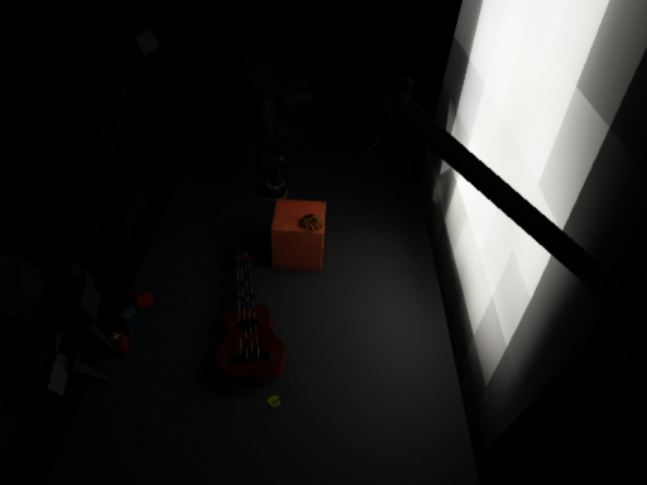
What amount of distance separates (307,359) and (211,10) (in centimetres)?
124.9

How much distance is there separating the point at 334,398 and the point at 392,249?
38.6cm

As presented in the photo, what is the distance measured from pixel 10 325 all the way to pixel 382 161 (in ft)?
3.270

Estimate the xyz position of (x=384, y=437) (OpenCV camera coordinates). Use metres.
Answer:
(0.091, 0.290, 0.742)

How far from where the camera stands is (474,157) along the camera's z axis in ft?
1.498

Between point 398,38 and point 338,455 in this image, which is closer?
point 338,455

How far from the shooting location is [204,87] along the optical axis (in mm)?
1796

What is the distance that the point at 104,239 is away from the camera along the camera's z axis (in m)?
1.125

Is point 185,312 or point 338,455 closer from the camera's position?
point 338,455

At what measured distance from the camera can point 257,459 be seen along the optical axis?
0.708 meters

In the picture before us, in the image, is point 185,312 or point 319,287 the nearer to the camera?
point 185,312

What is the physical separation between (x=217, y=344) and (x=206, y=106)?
1.221m

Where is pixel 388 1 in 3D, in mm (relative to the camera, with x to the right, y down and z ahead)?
(177, -656, 1362)

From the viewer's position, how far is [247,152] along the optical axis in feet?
4.411

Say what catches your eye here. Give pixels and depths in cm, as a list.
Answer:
- teal cube [132, 320]: 85.3 cm
- orange block [284, 233]: 94.4 cm

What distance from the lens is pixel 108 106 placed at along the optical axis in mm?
984

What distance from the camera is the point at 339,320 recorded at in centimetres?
91.1

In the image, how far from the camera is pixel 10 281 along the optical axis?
465 mm
